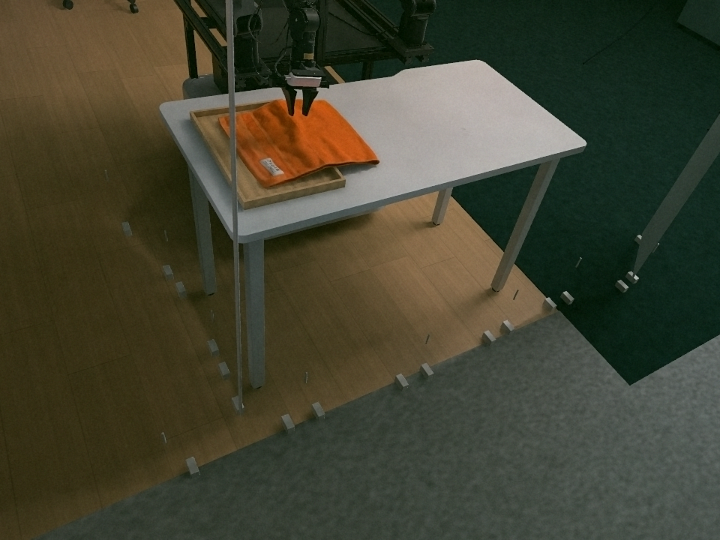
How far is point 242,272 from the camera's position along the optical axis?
2.24m

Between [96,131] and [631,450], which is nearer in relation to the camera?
[631,450]

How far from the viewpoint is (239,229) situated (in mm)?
1316

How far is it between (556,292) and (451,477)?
1.00m

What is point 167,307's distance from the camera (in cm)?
207.9

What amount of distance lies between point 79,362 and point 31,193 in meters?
0.91

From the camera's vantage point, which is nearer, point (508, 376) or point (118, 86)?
point (508, 376)

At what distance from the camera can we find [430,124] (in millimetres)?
1742

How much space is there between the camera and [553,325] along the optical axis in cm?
221.8

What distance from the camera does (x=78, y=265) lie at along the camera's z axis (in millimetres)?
2170

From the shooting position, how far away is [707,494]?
1.78 m

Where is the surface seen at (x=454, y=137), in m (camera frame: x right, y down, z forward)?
(0.292, -0.407, 1.709)

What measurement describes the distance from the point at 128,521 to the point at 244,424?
0.40m

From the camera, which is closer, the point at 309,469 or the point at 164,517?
the point at 164,517

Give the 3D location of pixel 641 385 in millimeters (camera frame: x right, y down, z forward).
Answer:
(1069, 440, 2057)

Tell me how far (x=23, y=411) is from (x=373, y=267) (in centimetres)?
127.8

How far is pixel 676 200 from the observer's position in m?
2.27

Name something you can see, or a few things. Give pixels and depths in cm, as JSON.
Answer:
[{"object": "wooden tray wall", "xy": [289, 193], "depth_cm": 139.7}]
